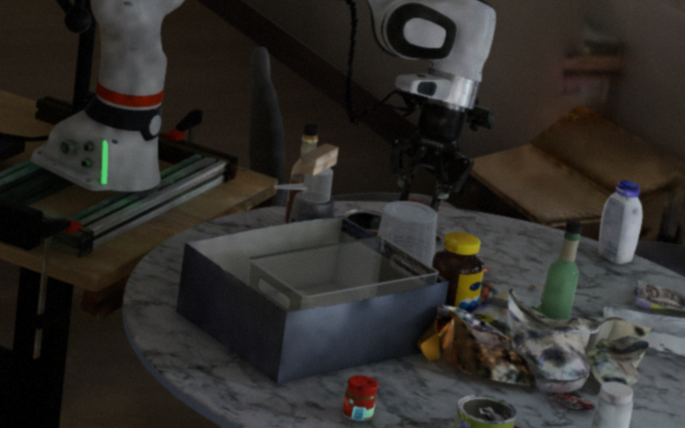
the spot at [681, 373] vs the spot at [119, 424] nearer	the spot at [681, 373]
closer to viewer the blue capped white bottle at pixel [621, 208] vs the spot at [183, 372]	the spot at [183, 372]
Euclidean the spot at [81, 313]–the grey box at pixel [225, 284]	1.9 m
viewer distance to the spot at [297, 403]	3.6 m
